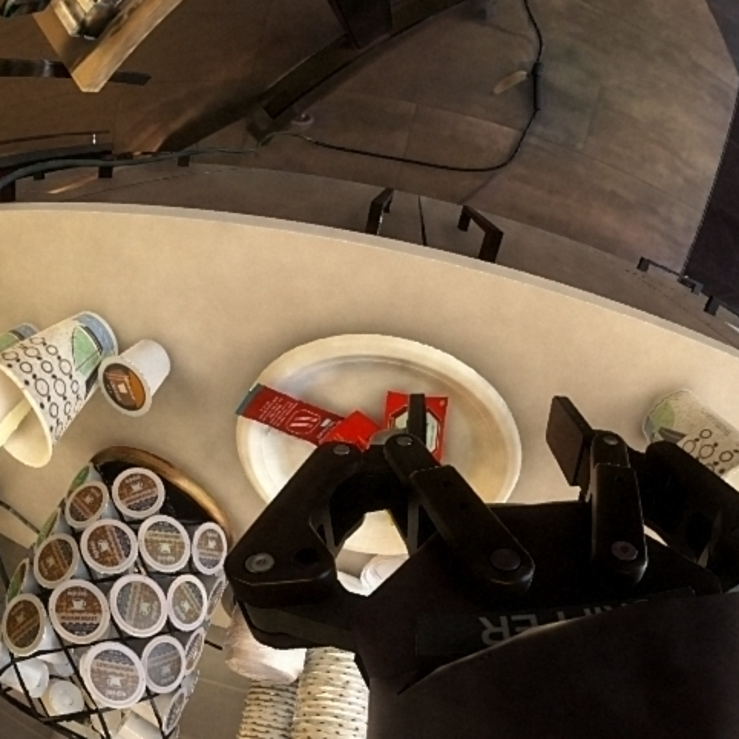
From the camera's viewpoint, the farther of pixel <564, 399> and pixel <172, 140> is pixel <172, 140>.
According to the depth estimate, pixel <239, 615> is 37.1 centimetres from the camera.
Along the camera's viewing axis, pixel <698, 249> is 95.4 centimetres out.
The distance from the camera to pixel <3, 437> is 22.4 centimetres.
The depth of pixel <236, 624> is 36.3 centimetres.
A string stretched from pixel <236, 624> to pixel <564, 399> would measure 40.3 centimetres.
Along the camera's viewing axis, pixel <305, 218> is 37.8 centimetres out.
